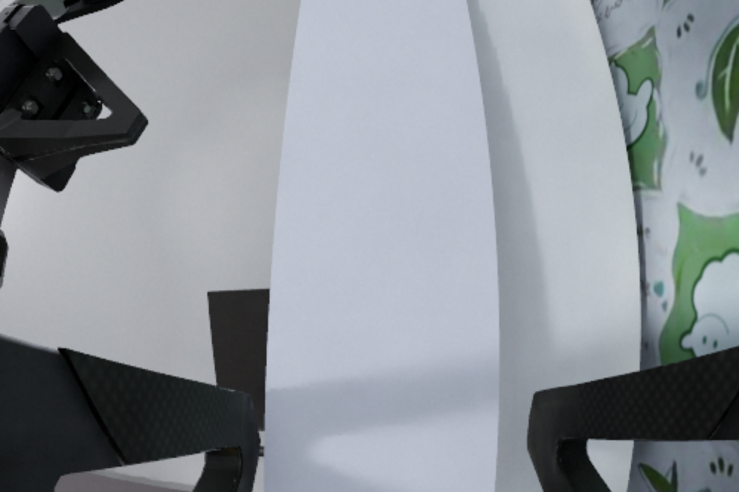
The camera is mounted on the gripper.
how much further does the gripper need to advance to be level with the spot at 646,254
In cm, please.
approximately 1.5 cm
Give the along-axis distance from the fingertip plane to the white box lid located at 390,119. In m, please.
approximately 0.011 m
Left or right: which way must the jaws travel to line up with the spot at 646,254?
right
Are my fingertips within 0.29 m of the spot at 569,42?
yes
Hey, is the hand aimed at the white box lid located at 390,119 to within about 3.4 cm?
no
